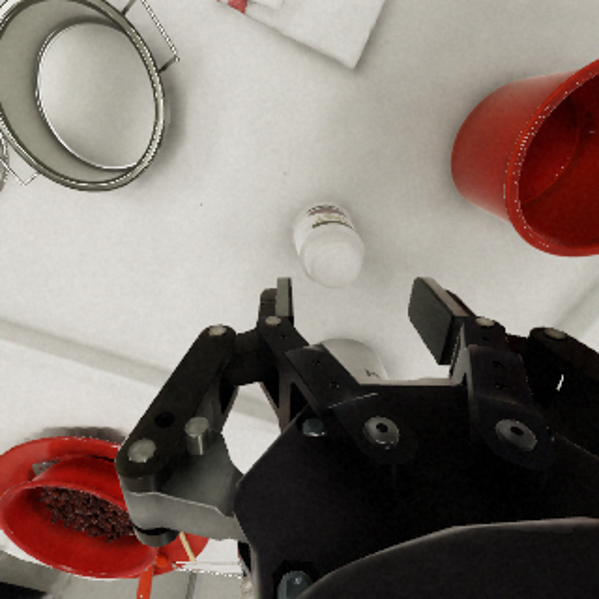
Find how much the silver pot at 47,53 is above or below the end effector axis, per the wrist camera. 107 mm up
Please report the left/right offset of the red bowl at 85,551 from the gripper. 242 mm to the left
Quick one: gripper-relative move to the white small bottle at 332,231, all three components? 1 mm to the left; 13 mm up; 55 mm forward
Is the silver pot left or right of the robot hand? Left
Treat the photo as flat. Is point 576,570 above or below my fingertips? Below
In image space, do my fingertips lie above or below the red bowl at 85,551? Above
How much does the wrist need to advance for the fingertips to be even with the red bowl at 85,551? 69 mm
